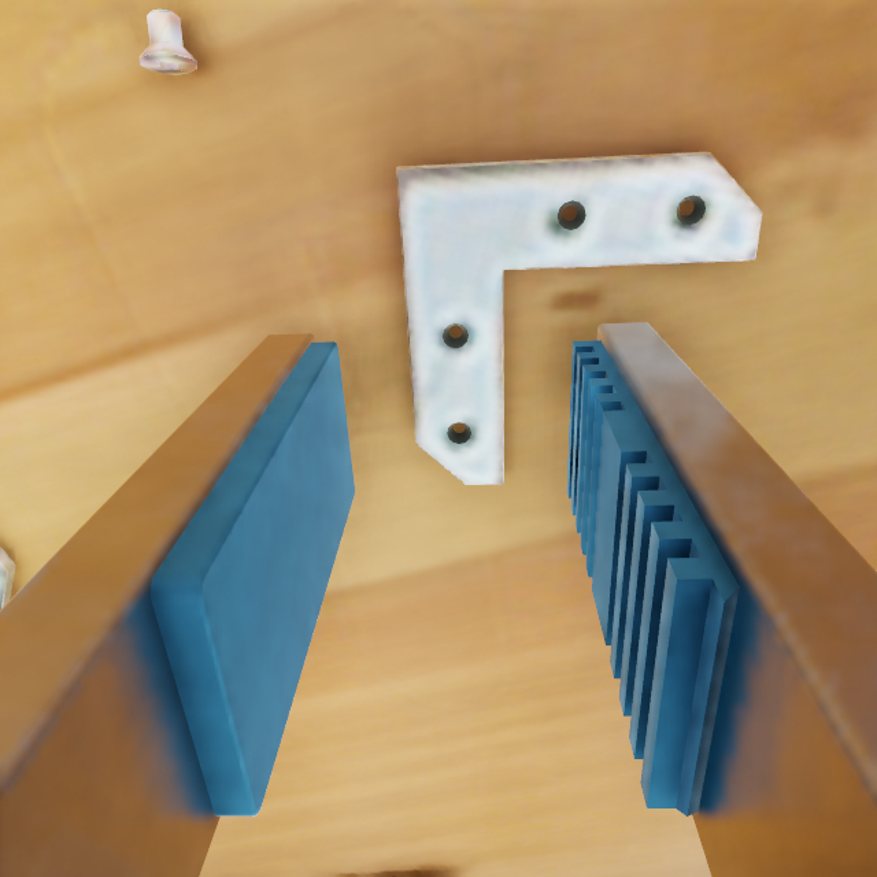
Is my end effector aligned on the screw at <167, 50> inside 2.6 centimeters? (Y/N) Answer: N
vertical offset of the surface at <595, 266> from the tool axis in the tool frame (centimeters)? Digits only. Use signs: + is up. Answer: 1.6
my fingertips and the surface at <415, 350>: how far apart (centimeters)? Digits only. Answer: 1.4
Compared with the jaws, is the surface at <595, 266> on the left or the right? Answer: right
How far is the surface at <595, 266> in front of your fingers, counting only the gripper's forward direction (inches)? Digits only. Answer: 0.5
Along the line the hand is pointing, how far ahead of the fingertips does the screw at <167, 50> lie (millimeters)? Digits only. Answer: 9
